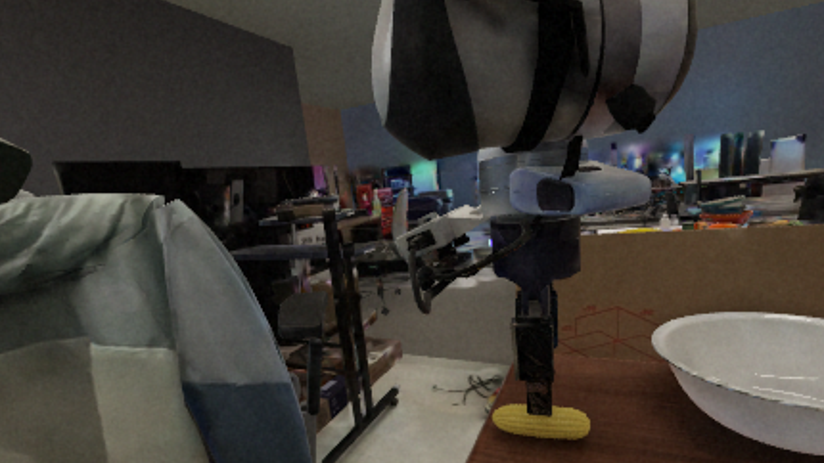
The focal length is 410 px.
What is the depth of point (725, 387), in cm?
32.3
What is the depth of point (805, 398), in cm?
40.2
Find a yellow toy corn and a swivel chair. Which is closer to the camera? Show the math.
Yellow toy corn: at (508, 419), depth: about 39.8 cm
Swivel chair: at (294, 320), depth: about 78.2 cm
Compare the depths: 39.8 < 78.2
Answer: yellow toy corn
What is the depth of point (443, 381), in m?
2.14
